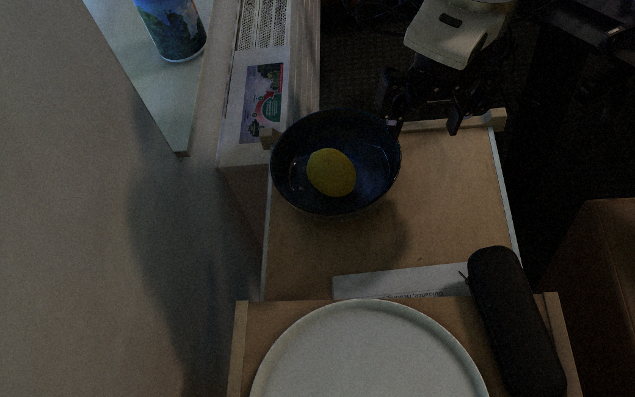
Please verify whether the lens is less than 50 inches from the black eyeglass case at (x=488, y=276). (yes/no) -> yes
Give me the depth of the point at (x=357, y=126). -> 32.3 inches
is the point at (x=468, y=151) closer than 70 inches to the camera
(yes/no) -> yes
I need to know: is the yellow lemon at (x=336, y=176) nearer the camera than the point at (x=77, y=223) is? (yes/no) -> no
What's the range from the camera to the point at (x=141, y=12)? -> 31.8 inches
How far does the point at (x=543, y=120) lie from the point of view of this shot? -> 45.2 inches
Checking: how far is the point at (x=171, y=30) from my camera right now? -> 32.6 inches
If I drew a straight line from the yellow lemon at (x=336, y=176) to the black eyeglass case at (x=488, y=276), how long would it be? -> 9.4 inches
